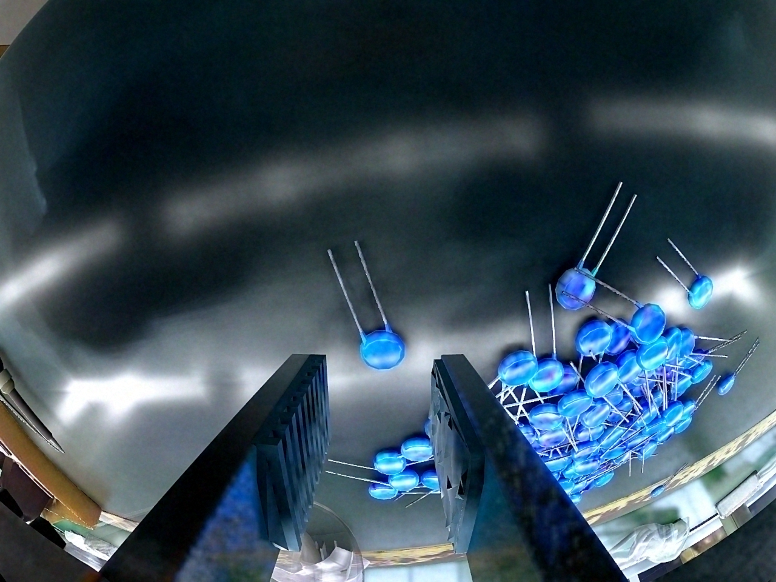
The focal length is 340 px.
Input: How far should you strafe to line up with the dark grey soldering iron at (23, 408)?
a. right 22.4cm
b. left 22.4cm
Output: b.
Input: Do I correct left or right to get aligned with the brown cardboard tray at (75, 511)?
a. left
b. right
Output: a.
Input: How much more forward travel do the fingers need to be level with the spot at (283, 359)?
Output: 1.9cm
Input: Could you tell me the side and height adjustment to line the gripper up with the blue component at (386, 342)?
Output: right 0.2cm / up 1.2cm
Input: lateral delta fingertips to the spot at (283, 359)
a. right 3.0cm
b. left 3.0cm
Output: b.
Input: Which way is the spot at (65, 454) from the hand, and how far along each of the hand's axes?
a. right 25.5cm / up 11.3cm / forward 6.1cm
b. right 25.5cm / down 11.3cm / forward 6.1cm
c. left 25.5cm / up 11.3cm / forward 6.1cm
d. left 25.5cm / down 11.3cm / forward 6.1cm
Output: d.
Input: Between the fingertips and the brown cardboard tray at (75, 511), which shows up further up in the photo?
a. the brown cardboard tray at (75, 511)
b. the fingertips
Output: b.
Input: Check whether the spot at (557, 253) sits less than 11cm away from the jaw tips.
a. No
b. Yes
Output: b.
